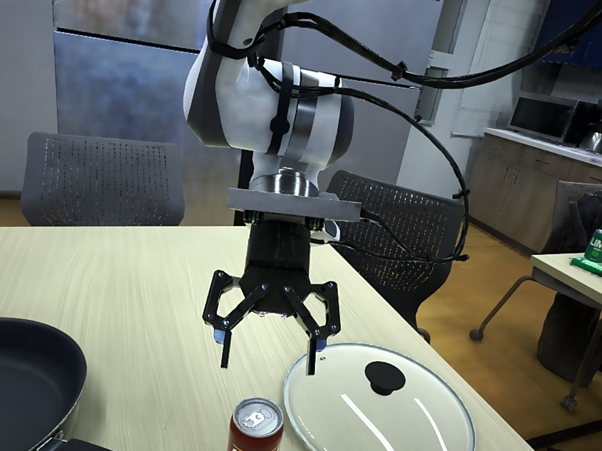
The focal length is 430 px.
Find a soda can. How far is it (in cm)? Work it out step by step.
Pixel: (253, 421)
Endpoints: (228, 432), (281, 439)
Apparent size = sqrt((281 - 228)^2 + (439 - 432)^2) = 53 px
Real size: about 5.6 cm
Depth = focal length * real size / apparent size = 430 * 5.6 / 53 = 45.4 cm
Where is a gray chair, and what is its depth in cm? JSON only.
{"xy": [38, 161], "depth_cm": 124.0}
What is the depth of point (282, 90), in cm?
41.6
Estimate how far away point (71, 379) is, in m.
0.578
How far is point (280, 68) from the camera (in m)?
0.435
